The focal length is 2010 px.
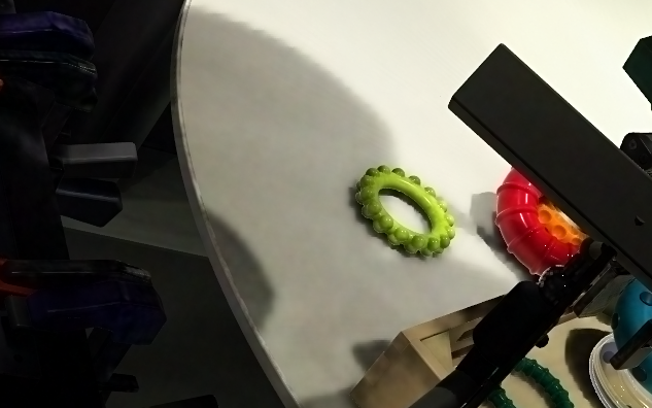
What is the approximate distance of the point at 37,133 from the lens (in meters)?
1.286

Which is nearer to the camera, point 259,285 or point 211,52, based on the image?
point 259,285

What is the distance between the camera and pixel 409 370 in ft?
3.458

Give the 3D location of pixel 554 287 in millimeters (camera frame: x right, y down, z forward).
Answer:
(94, 34, 822)

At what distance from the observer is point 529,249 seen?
49.65 inches

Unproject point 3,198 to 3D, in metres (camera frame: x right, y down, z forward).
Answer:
(-0.192, -0.003, 1.203)

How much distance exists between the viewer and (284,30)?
1.324 m

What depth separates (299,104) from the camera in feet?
4.160

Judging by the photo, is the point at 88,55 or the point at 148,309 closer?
the point at 148,309

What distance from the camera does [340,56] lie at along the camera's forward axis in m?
1.340

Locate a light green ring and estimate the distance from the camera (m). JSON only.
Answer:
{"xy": [432, 207], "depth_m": 1.248}

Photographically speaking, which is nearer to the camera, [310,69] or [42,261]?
[42,261]

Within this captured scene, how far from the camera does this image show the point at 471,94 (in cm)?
78.9

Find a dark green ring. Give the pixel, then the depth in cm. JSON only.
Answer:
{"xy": [540, 375], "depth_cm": 117.9}

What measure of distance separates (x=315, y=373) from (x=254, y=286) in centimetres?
6.2

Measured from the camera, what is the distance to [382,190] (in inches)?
49.22

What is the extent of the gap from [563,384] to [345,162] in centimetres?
19.4

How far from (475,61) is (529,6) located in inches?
5.35

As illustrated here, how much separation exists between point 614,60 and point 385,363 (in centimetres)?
58.1
